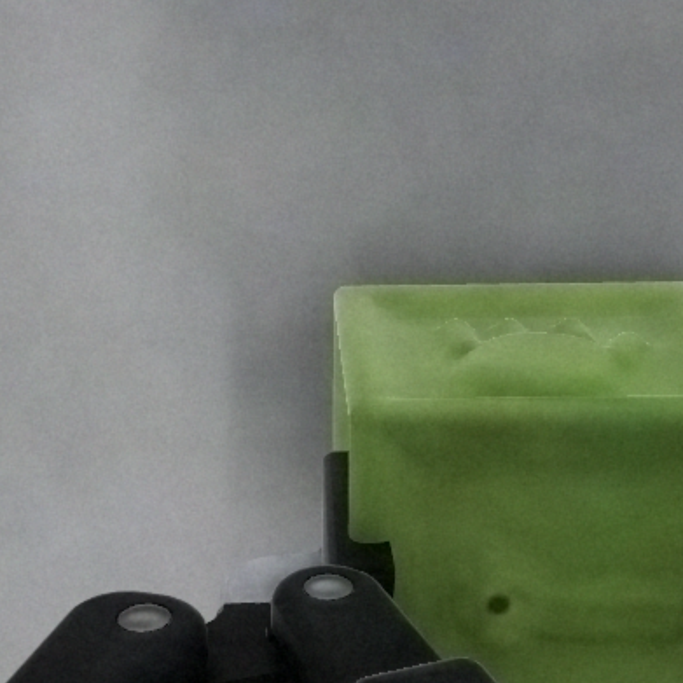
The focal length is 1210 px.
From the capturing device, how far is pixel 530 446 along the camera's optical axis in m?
0.135

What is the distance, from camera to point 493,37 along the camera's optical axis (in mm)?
199

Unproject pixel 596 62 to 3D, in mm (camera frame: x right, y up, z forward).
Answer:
(41, 45, 201)

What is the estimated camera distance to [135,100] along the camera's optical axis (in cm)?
19.9

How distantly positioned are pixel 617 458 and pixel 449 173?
81 millimetres

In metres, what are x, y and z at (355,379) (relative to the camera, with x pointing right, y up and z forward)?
(0.002, -0.004, 0.141)

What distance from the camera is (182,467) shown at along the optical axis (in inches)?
8.57

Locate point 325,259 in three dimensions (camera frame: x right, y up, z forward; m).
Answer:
(-0.003, 0.014, 0.208)

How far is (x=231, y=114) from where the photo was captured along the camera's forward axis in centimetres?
20.0

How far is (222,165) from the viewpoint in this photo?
0.202m

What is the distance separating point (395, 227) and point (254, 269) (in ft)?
0.082

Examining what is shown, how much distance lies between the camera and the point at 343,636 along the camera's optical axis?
11.2 centimetres

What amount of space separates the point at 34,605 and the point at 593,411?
13.2 centimetres

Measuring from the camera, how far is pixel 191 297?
209mm

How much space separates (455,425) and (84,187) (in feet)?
0.314

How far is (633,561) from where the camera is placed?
0.463 feet
